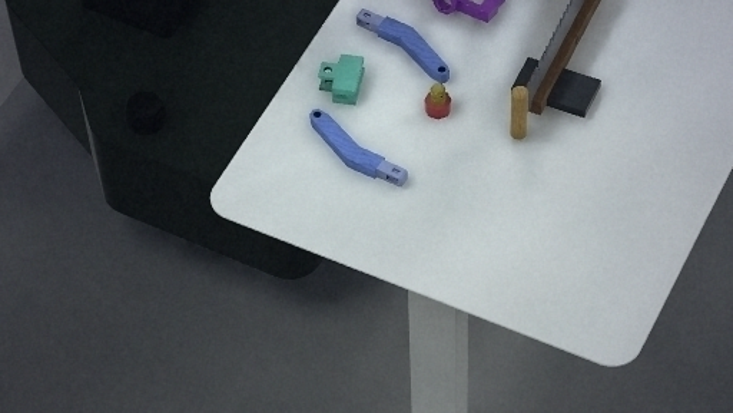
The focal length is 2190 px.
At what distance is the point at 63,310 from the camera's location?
370.9cm

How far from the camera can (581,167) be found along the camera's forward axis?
2.874 metres

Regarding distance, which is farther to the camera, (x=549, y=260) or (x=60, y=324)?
(x=60, y=324)

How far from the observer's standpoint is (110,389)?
11.852ft

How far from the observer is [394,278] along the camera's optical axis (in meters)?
2.776

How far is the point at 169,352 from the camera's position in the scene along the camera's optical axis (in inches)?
143.88

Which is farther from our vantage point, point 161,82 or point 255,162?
point 161,82

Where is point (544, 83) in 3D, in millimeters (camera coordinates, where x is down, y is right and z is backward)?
(-163, 238, -2924)

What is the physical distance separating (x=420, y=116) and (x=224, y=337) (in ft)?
2.846

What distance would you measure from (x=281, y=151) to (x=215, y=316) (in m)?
0.843

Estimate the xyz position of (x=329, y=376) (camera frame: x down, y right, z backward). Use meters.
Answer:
(0.280, -0.060, -3.620)

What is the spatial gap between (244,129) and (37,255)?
0.492m

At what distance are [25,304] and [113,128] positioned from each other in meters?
0.383

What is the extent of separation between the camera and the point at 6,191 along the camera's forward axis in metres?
3.865

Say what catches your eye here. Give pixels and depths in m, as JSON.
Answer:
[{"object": "screw", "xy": [440, 105], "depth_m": 2.919}, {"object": "teal-green block", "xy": [342, 73], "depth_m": 2.944}, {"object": "long bar", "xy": [567, 91], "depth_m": 2.934}]

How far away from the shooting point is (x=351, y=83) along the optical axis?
115.47 inches

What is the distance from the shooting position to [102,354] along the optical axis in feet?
11.987

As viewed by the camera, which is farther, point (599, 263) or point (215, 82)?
point (215, 82)
